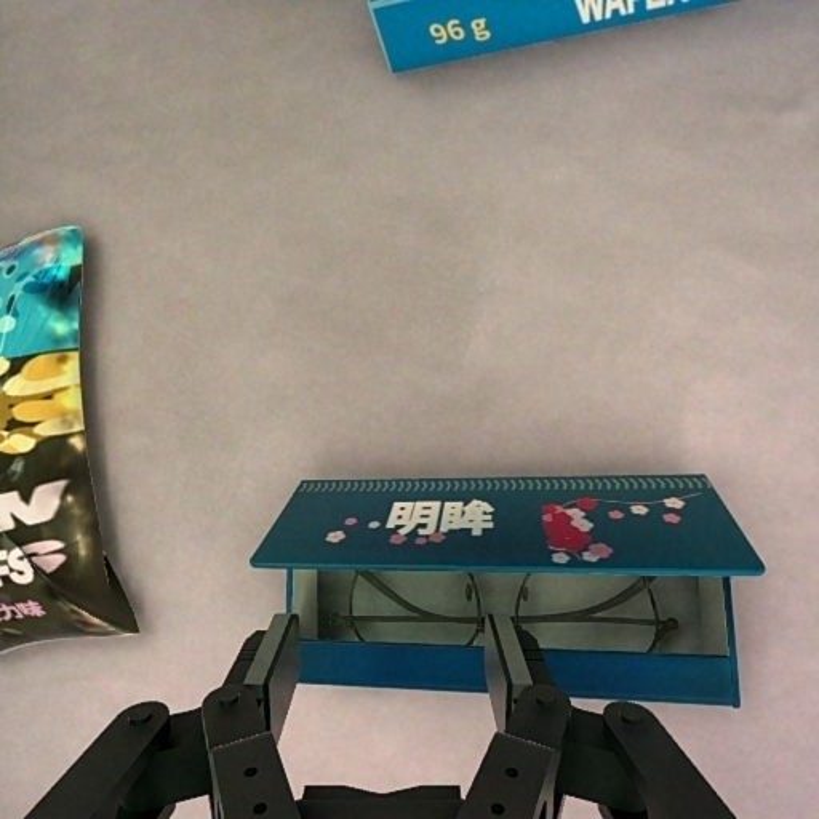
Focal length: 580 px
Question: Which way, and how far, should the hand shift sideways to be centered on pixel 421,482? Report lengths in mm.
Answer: right 10

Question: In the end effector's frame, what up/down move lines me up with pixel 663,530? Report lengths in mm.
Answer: up 34

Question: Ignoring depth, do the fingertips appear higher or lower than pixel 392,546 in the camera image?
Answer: Lower.

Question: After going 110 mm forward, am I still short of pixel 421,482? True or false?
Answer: False.

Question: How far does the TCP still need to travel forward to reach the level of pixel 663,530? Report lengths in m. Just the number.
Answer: 0.009

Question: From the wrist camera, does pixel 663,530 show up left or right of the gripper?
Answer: right

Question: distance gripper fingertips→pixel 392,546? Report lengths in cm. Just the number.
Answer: 3.0

